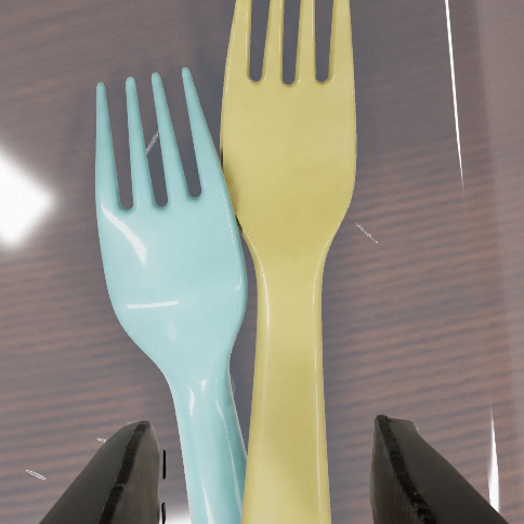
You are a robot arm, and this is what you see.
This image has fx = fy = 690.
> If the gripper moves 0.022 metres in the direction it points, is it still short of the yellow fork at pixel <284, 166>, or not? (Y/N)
Y
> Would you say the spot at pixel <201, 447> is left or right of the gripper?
left
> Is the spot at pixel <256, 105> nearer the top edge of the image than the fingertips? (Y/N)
Y
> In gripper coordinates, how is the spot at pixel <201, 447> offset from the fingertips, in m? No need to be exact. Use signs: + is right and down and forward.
(-0.01, 0.03, 0.03)
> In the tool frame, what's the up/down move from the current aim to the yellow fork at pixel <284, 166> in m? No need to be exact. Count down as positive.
-0.02
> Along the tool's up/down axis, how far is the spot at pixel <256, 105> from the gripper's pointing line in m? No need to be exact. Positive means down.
-0.03
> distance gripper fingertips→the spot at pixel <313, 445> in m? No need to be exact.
0.04
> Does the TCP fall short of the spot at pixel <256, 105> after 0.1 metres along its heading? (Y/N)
N
